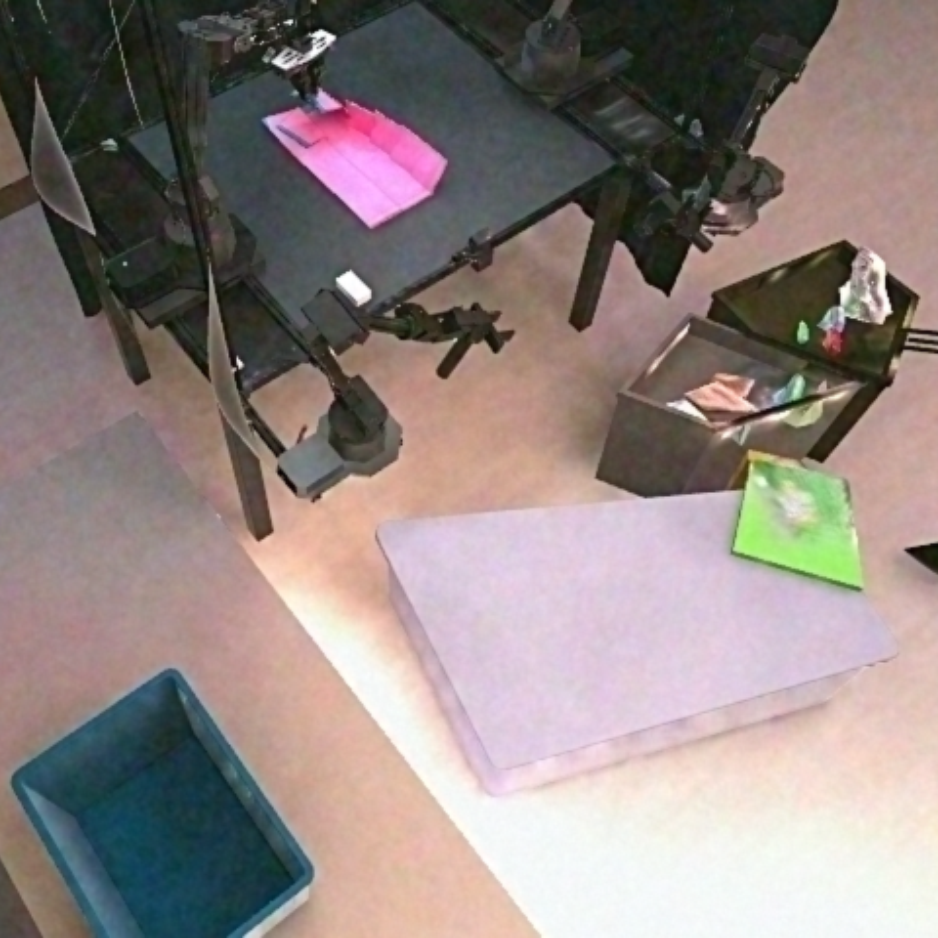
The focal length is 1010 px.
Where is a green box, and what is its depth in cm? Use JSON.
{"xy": [819, 536], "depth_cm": 223.7}
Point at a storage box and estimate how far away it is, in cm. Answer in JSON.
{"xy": [583, 684], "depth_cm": 208.1}
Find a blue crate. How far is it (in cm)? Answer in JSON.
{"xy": [155, 837], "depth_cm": 153.3}
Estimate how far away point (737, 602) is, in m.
2.176
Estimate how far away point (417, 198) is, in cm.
216.1
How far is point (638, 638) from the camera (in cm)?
213.4
